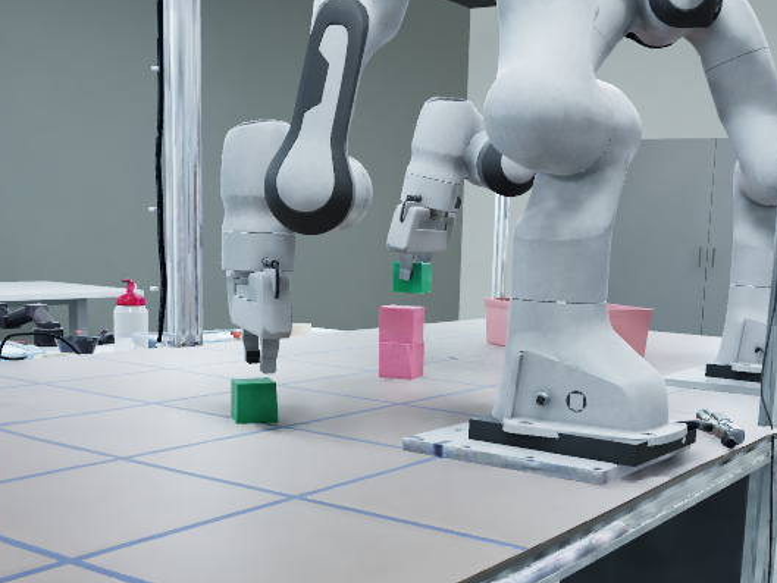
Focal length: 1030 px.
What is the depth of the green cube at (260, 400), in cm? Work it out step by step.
True size ≈ 5.9 cm
Opposite edges: (230, 402), (277, 399)
Size in pixels = √((277 - 230)² + (402 - 399)²) = 47 px
Depth = focal length × true size / size in pixels = 1030 × 5.9 / 47 = 129.3 cm
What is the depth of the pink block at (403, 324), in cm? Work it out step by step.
True size ≈ 7.8 cm
Opposite edges: (378, 324), (424, 324)
Size in pixels = 424 - 378 = 46 px
Depth = focal length × true size / size in pixels = 1030 × 7.8 / 46 = 174.7 cm
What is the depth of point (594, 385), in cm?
109.3
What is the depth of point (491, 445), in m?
1.13
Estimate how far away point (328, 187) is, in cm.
112.0
